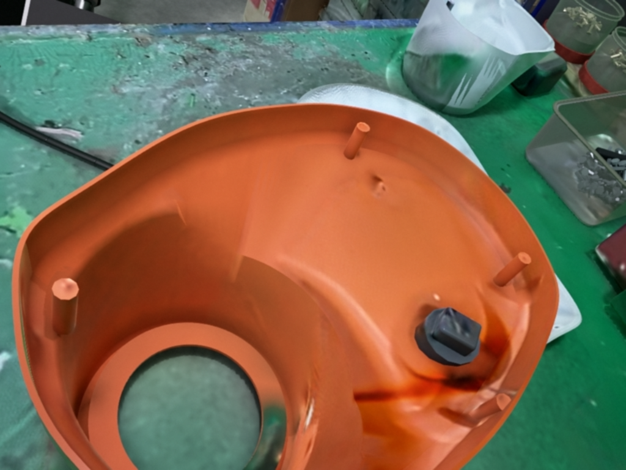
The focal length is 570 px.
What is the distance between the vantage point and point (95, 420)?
0.975 ft

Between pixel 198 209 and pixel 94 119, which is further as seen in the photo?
pixel 94 119

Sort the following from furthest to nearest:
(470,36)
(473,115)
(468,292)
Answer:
(473,115) → (470,36) → (468,292)

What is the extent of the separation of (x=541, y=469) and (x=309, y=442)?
18.0cm

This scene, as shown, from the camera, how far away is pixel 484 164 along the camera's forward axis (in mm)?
579

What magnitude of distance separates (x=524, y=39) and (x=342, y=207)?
40.1 centimetres

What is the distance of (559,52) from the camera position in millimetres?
735

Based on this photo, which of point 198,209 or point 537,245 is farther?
point 537,245

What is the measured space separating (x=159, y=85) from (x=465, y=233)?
0.937 feet

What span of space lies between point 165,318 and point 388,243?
0.483 feet

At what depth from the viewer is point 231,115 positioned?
0.969ft

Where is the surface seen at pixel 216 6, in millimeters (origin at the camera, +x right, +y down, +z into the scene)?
(-309, -733, 1836)

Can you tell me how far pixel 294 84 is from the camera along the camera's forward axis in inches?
21.87

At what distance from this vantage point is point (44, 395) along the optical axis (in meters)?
0.20

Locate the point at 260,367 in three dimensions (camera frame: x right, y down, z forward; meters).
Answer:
(-0.032, 0.080, 0.347)

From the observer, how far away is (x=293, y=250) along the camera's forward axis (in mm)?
337

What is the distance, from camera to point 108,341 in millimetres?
324

